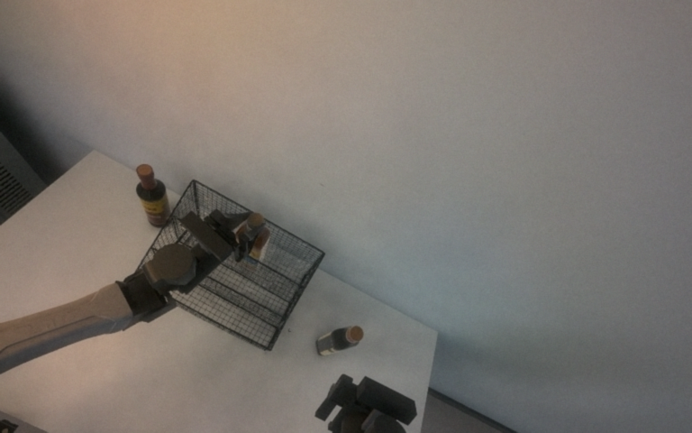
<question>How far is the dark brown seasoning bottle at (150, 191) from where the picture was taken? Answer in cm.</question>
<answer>75.6 cm</answer>
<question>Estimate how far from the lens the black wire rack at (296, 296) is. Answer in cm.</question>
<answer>81.6 cm</answer>
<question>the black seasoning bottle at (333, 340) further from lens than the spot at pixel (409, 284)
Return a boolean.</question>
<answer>false</answer>
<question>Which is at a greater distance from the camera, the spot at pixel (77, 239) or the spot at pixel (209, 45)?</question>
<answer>the spot at pixel (77, 239)</answer>
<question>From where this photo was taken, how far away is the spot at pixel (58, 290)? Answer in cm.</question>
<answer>75.9 cm</answer>
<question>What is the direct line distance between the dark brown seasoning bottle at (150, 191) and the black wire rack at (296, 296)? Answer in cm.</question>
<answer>43.2 cm</answer>
